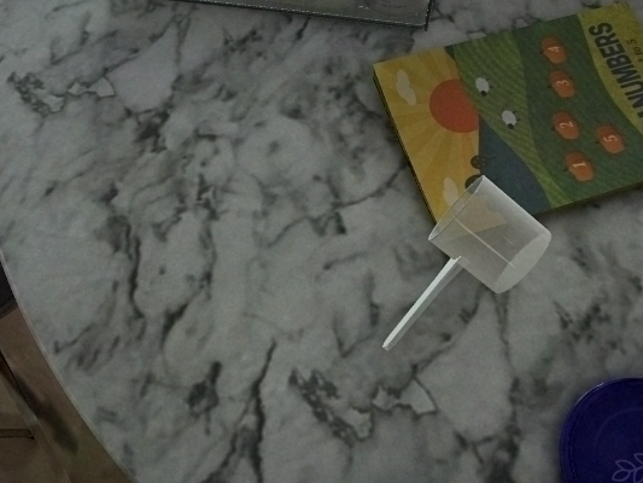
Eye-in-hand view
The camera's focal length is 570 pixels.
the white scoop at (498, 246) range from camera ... 11.3 in
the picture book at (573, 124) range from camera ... 14.3 in
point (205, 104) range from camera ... 15.4 in
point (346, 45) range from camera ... 16.1 in
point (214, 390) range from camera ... 12.1 in
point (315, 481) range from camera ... 11.3 in
